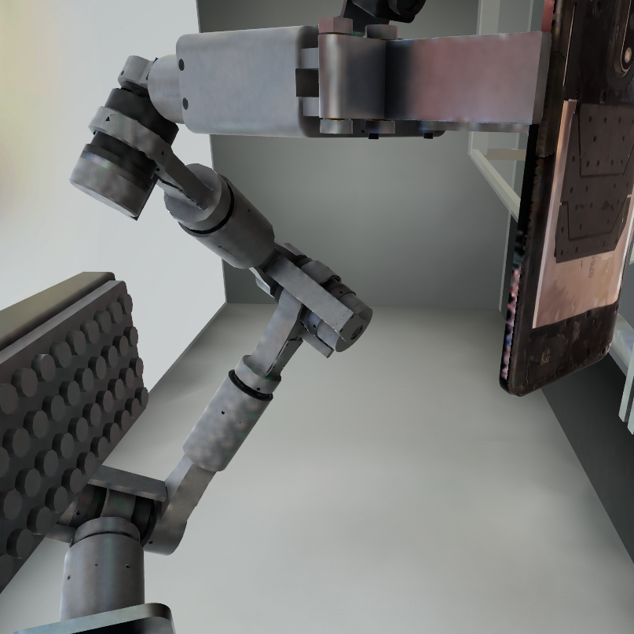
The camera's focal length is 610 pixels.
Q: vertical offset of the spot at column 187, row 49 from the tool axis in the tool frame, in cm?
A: 5.7 centimetres up.
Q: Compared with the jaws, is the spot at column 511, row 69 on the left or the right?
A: Right.
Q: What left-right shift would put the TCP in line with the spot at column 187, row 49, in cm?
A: 9.4 centimetres to the left.
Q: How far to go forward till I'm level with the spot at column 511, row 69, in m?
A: 0.099 metres.
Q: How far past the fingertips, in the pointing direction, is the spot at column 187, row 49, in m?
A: 0.226 metres.
